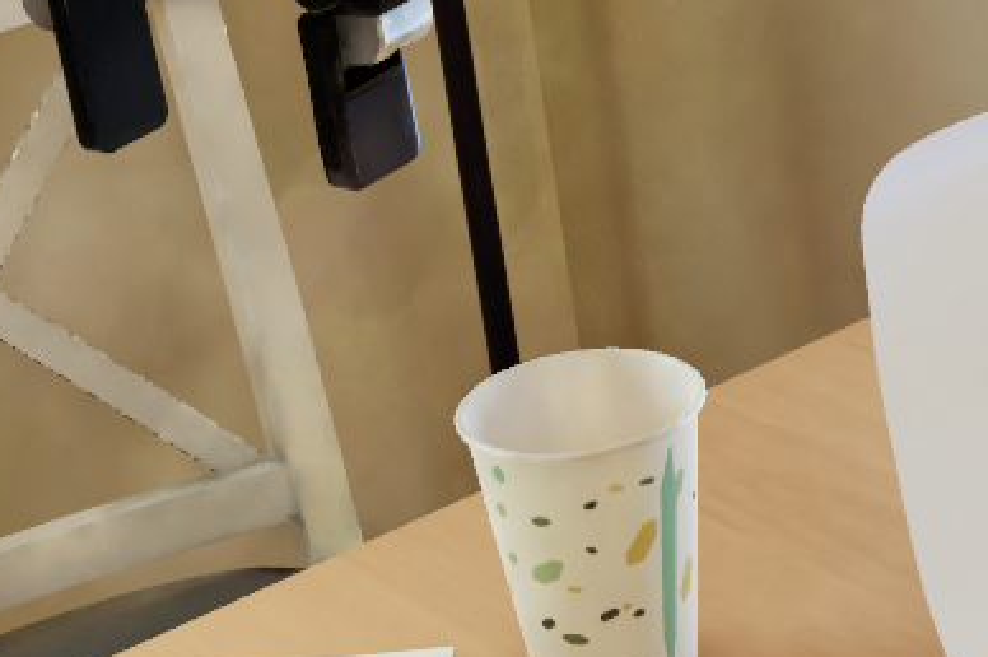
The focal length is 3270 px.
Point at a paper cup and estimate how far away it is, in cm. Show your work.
Position in the image: (581, 576)
Edges: (494, 530), (697, 530)
Size in the image = 697 - 494 = 203 px
Actual size ~ 7.2 cm
Depth = focal length * actual size / size in the image = 3270 * 7.2 / 203 = 116.0 cm
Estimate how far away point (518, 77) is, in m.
2.237
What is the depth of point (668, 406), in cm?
118.5
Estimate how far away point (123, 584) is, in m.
2.172
